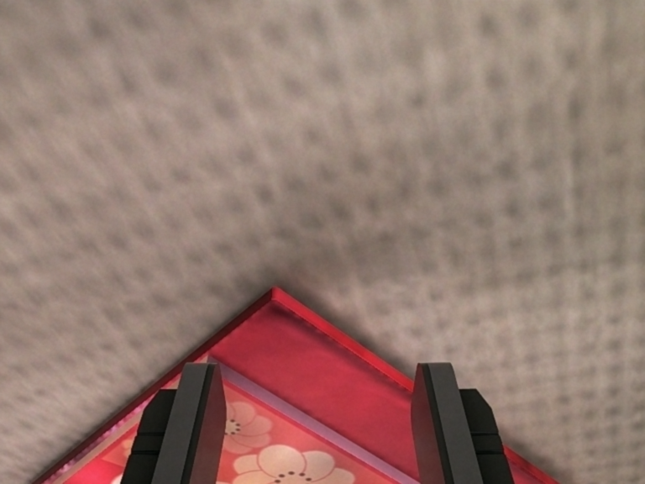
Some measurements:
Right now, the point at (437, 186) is 5.8 cm from the gripper tips.
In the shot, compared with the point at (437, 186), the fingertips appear lower.
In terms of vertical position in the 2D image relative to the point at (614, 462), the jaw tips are further up.
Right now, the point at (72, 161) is 7.9 cm from the gripper tips.
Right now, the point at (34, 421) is 12.0 cm from the gripper tips.
